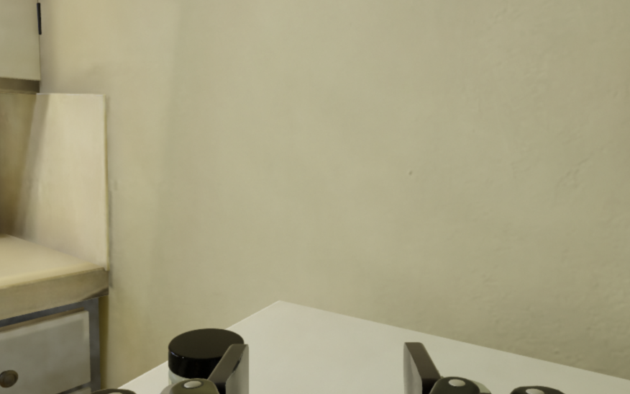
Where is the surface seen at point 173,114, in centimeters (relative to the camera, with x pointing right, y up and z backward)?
(-25.3, 14.8, -94.2)

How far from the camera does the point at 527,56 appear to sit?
571mm

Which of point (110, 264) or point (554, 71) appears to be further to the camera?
point (110, 264)

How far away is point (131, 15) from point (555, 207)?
822 millimetres

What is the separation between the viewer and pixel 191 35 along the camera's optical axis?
0.894 metres

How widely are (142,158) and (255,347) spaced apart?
24.58 inches

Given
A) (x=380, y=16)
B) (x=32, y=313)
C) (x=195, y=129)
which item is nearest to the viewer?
(x=380, y=16)

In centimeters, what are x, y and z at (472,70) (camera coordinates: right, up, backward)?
(18.8, 15.0, -60.9)

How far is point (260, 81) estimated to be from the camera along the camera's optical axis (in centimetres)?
81.1

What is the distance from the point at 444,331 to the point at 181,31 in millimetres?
658

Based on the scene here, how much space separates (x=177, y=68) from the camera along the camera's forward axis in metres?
0.923

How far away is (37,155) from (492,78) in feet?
3.507

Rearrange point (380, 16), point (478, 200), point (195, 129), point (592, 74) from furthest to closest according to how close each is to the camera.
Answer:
point (195, 129) → point (380, 16) → point (478, 200) → point (592, 74)

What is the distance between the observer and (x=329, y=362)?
1.538 feet

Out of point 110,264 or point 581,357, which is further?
point 110,264

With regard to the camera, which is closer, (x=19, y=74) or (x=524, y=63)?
(x=524, y=63)

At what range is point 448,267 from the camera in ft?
2.132

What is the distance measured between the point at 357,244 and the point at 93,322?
28.42 inches

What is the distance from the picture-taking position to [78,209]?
1.151 meters

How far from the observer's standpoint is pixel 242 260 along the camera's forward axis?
0.871 m

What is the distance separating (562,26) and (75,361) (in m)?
1.104

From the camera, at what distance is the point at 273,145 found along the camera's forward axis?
2.646 feet

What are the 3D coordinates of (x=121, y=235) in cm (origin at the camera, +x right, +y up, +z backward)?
(-39.8, -8.0, -107.7)
